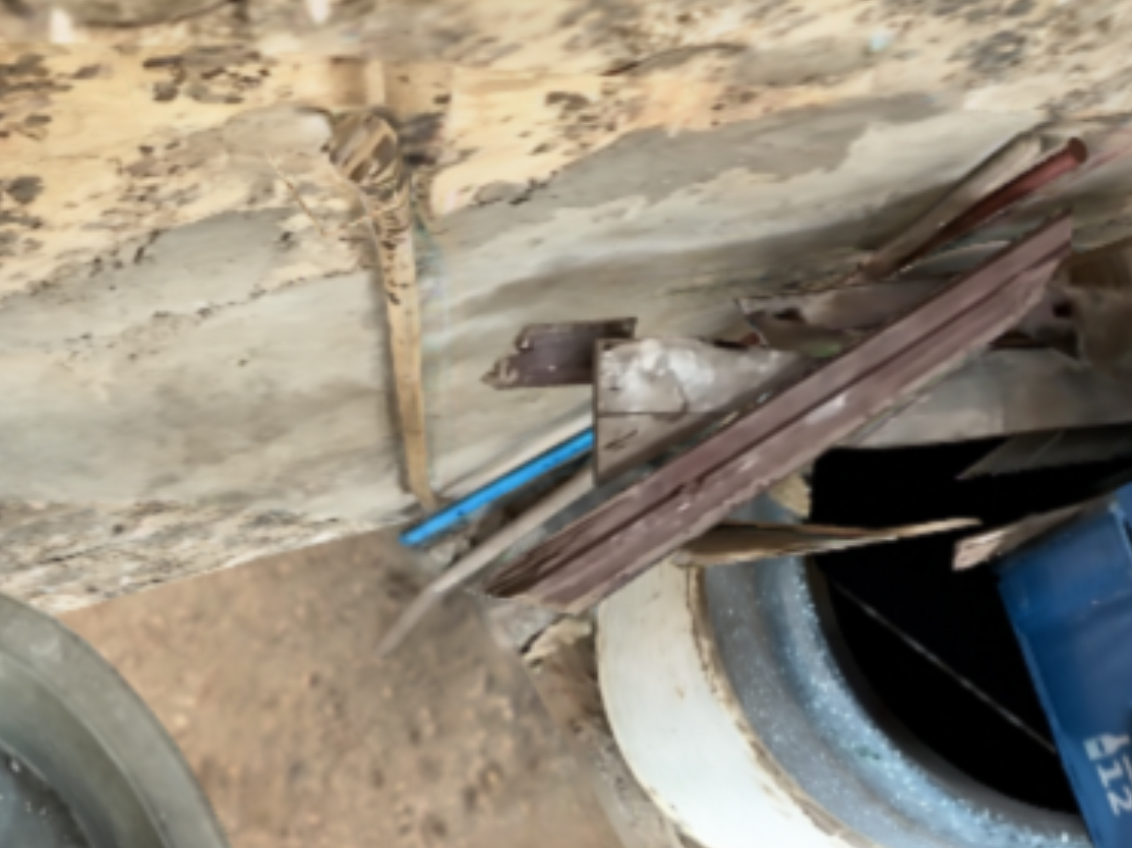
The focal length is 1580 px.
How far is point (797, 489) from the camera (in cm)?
131.1
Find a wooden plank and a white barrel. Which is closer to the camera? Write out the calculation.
Wooden plank: at (602, 544), depth ≈ 117.0 cm
White barrel: at (648, 681), depth ≈ 175.5 cm
Comparison: 117.0 < 175.5
Answer: wooden plank
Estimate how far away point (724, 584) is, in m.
1.43
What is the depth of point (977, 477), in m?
1.33
